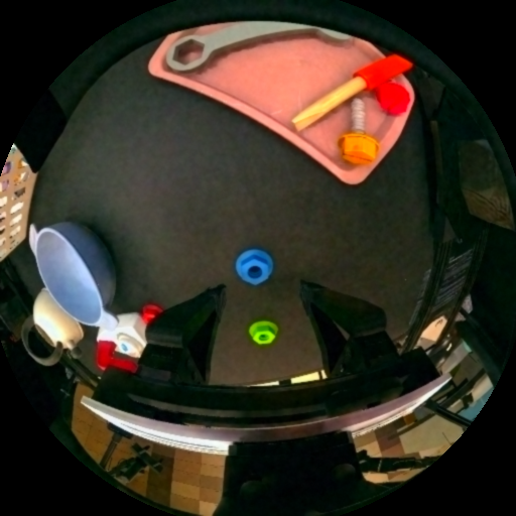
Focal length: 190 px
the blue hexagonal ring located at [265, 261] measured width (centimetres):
3.2
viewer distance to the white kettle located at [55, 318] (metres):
0.159
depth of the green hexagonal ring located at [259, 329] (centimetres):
20.5
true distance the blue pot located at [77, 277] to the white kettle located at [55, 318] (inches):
4.4
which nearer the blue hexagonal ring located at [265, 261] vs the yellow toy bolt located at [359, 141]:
yellow toy bolt
